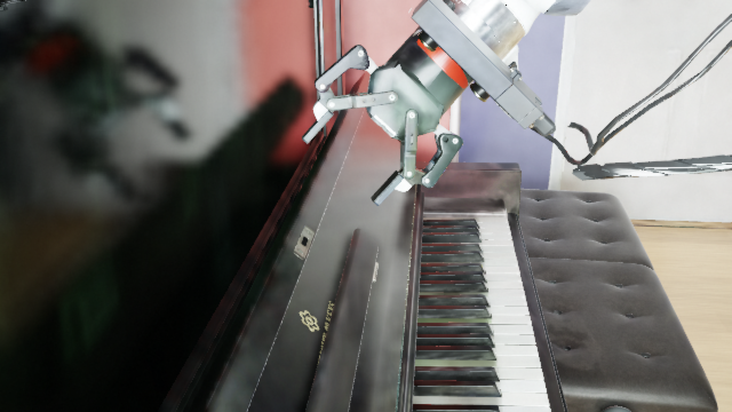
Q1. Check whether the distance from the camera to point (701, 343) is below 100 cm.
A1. no

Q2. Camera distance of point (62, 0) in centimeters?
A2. 37.0

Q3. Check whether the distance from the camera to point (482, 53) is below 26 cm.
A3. no

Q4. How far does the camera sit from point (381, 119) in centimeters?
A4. 71.1

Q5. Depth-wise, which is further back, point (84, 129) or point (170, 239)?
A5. point (170, 239)

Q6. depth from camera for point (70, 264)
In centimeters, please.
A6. 38.5

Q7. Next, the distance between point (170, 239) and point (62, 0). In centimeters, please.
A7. 20.5

